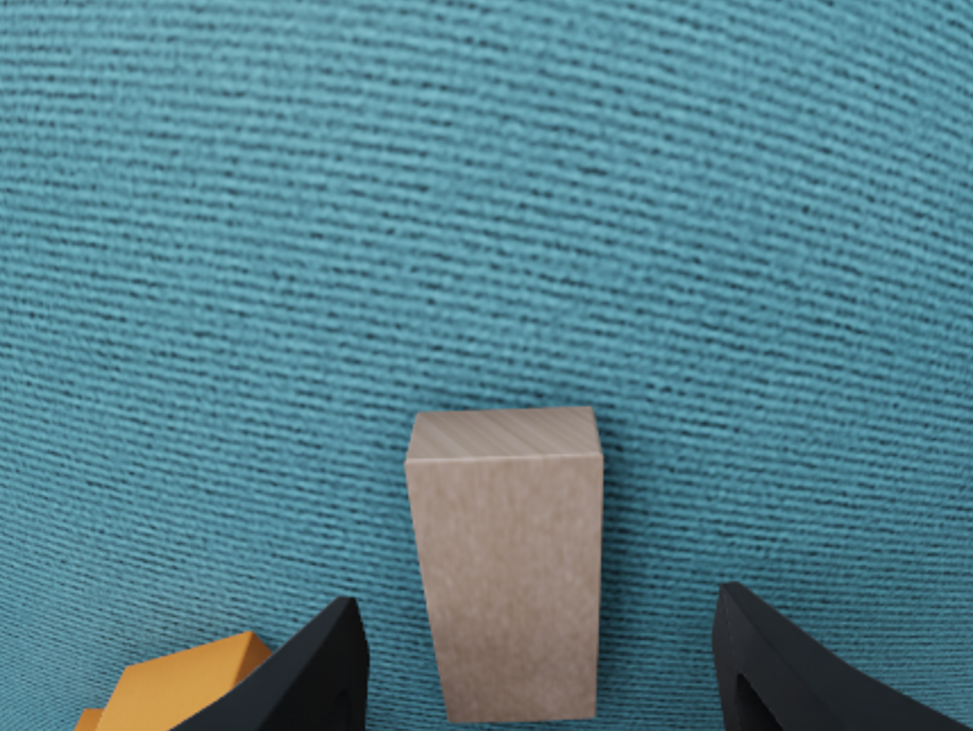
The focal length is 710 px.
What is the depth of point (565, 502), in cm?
9.7
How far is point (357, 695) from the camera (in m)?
0.098
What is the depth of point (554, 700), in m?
0.116
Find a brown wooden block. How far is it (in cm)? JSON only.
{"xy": [529, 616], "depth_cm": 10.7}
